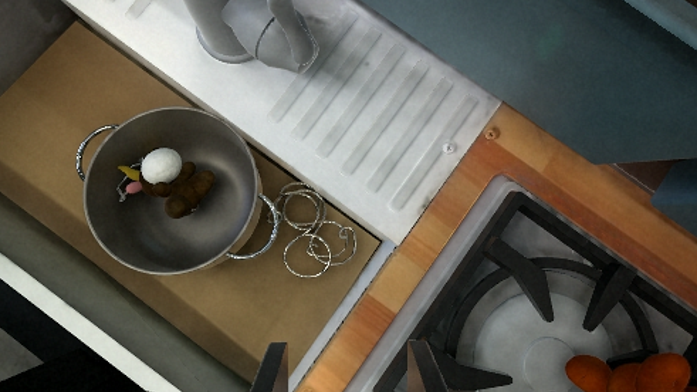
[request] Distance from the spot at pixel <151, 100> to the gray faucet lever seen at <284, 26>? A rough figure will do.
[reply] Around 23 cm
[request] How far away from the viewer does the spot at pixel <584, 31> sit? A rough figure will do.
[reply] Around 14 cm
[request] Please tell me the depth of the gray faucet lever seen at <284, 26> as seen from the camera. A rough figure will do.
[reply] Around 20 cm
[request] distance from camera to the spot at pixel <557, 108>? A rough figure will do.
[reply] Around 20 cm
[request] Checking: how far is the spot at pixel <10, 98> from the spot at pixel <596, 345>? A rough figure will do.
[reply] Around 46 cm
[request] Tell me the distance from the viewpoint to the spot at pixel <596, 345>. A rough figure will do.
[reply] Around 24 cm
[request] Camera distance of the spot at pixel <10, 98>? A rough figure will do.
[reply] Around 37 cm
